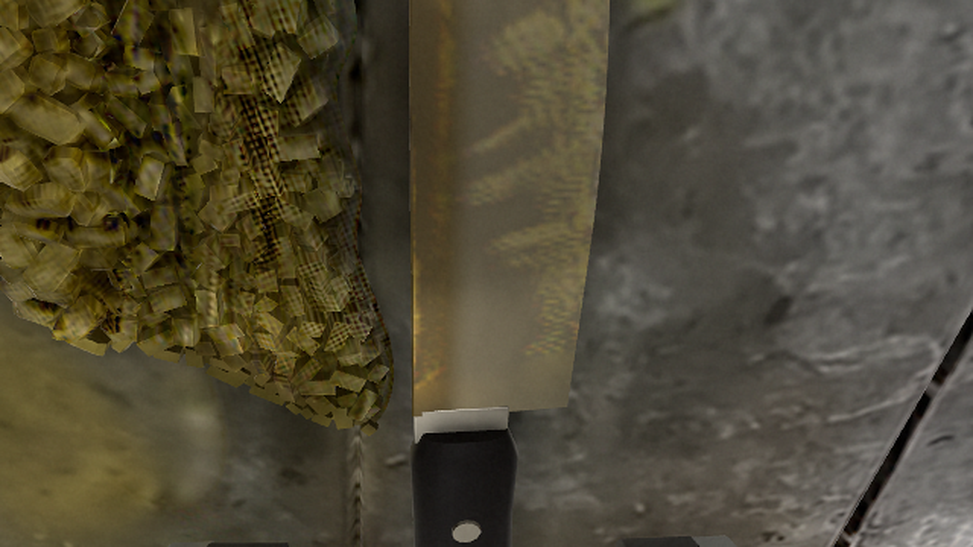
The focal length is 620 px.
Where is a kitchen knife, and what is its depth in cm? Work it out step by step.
Position in the image: (537, 187)
Opposite edges: (410, 273), (586, 273)
Apparent size = 586 - 410 = 176 px
Real size ≈ 2.2 cm
Depth = focal length * real size / apparent size = 620 * 2.2 / 176 = 7.8 cm
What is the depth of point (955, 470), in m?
0.103
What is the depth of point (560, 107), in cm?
6.7
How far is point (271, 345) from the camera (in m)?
0.079
